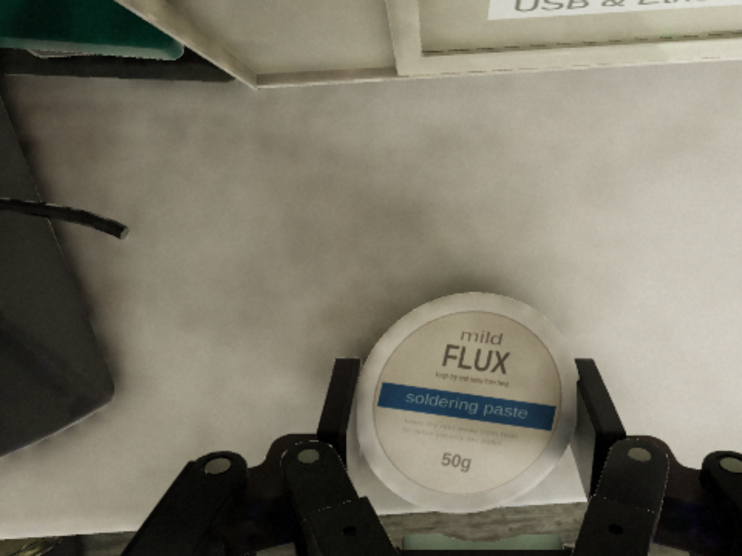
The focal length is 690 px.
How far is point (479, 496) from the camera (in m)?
0.176
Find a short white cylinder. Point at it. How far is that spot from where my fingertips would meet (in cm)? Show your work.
Where the fingertips would meet: at (462, 372), depth ≈ 20.0 cm
Short white cylinder: at (498, 408), depth ≈ 17.8 cm
Ahead = object depth - fingertip depth = 17.8 - 20.0 = -2.2 cm
Right of the fingertips ≈ 0.8 cm
Down from the fingertips ≈ 0.6 cm
Total distance = √(ahead² + right² + down²) = √((-2.2)² + 0.8² + 0.6²) = 2.4 cm
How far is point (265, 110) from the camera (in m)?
0.215
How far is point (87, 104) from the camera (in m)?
0.216
